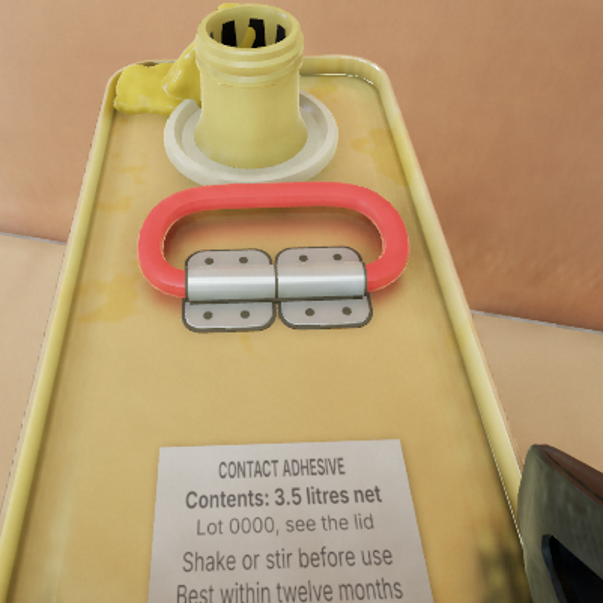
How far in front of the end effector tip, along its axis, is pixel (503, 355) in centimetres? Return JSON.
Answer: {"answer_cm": 26.4}
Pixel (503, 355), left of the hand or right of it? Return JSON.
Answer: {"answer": "right"}
